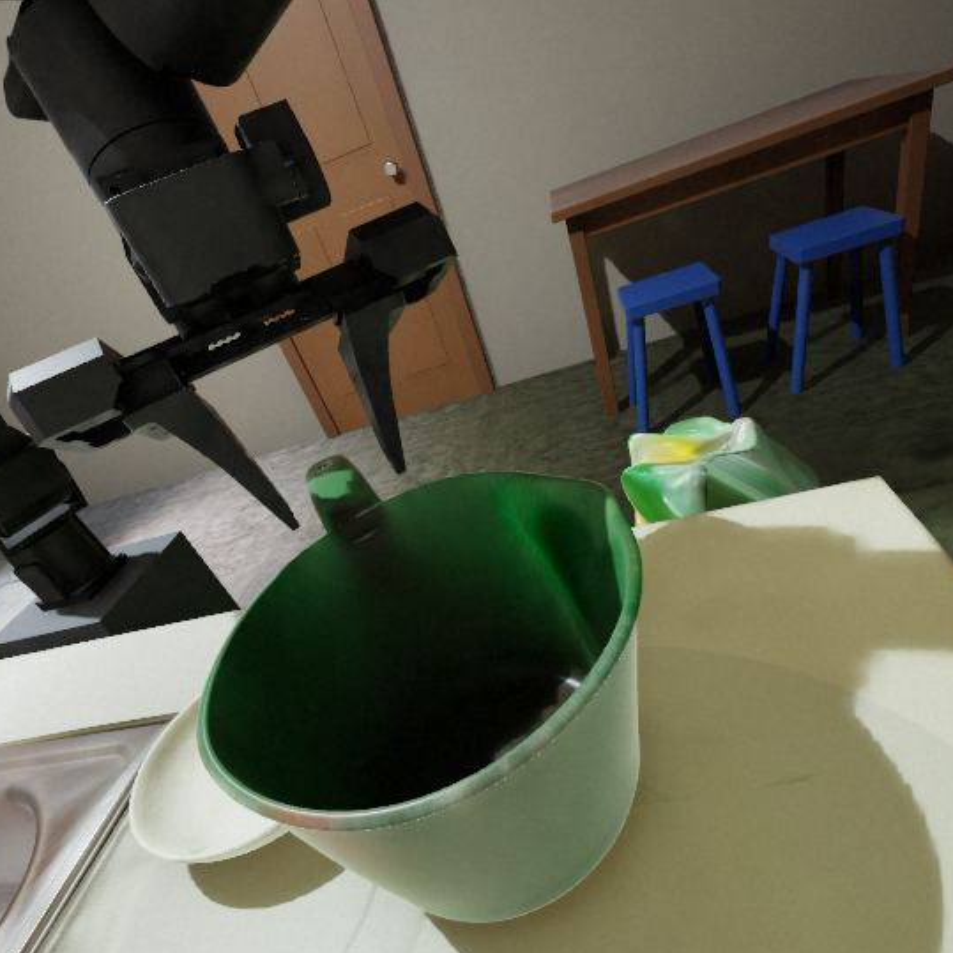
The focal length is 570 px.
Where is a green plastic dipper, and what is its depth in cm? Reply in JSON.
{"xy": [437, 672], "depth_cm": 28.5}
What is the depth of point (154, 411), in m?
0.223
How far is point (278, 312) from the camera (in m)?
0.245
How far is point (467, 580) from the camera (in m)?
0.267
